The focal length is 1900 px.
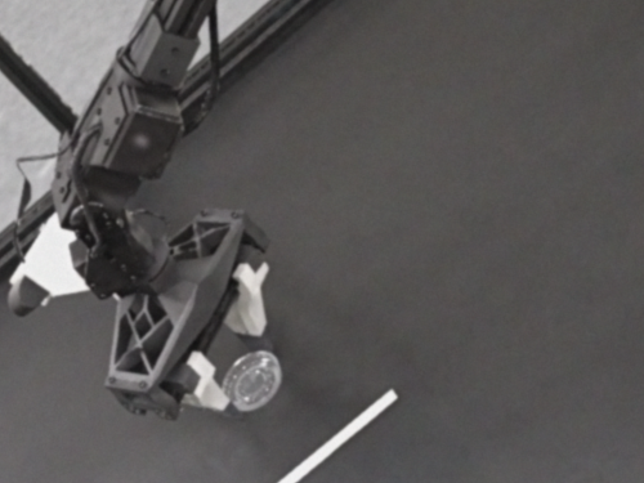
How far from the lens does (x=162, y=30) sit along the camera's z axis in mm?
1118

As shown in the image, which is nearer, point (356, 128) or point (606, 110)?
point (606, 110)

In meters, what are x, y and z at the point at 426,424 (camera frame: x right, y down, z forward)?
(0.068, 0.119, 1.245)

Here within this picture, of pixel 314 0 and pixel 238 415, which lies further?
pixel 314 0

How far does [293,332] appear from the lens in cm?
136.3

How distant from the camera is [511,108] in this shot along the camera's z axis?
138.4 cm

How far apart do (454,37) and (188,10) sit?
1.299 feet

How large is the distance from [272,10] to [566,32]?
280 millimetres

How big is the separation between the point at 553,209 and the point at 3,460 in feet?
1.53

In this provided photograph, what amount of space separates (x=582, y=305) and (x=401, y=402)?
0.447 ft

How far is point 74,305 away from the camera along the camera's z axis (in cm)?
151.6

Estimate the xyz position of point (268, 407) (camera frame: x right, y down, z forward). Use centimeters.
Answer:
(-3.7, 11.7, 133.1)

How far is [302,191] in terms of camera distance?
1452 mm

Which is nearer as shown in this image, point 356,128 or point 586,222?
point 586,222

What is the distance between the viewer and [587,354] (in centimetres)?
121.0

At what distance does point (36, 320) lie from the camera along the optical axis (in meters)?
1.53

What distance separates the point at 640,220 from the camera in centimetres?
125.4
